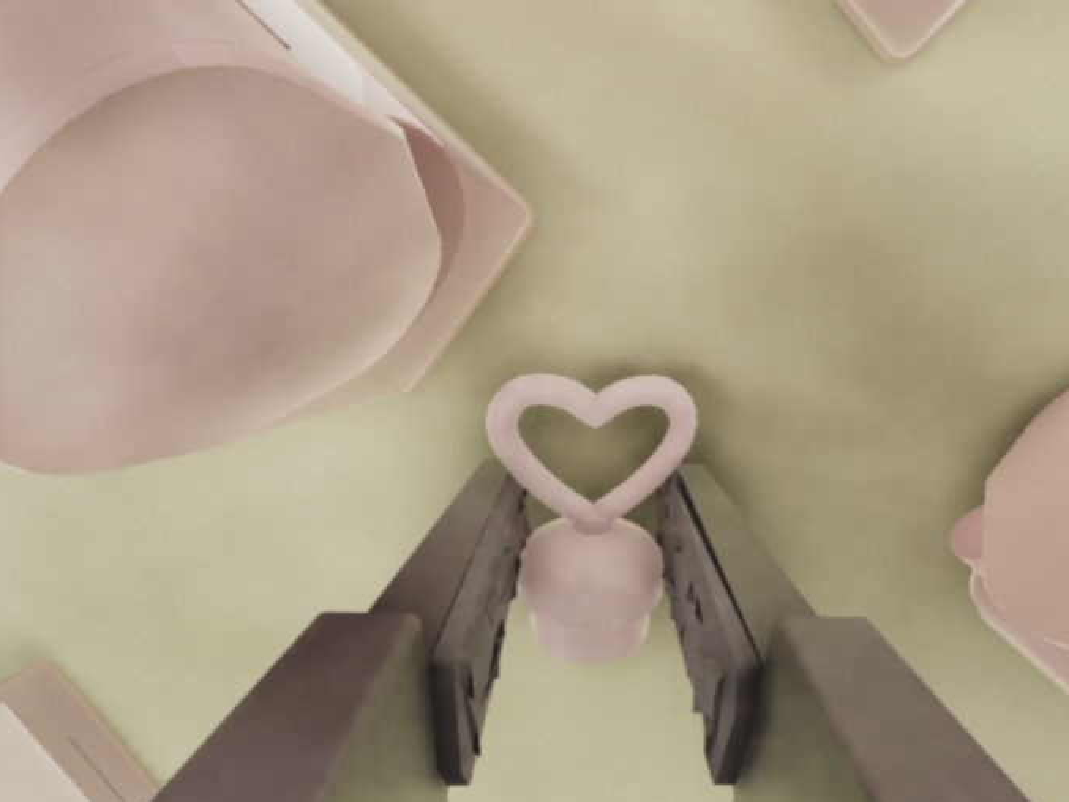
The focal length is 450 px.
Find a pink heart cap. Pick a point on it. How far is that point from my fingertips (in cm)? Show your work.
Where the fingertips would meet: pixel (593, 509), depth ≈ 7.4 cm
Pink heart cap: pixel (580, 595), depth ≈ 5.8 cm
Ahead = object depth - fingertip depth = 5.8 - 7.4 = -1.6 cm
Right of the fingertips ≈ -0.1 cm
Down from the fingertips ≈ 1.0 cm
Distance = sqrt(ahead^2 + right^2 + down^2) = sqrt((-1.6)^2 + (-0.1)^2 + 1.0^2) = 1.9 cm
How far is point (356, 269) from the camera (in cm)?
4.7
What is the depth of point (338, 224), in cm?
4.0
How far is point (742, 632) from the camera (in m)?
0.039
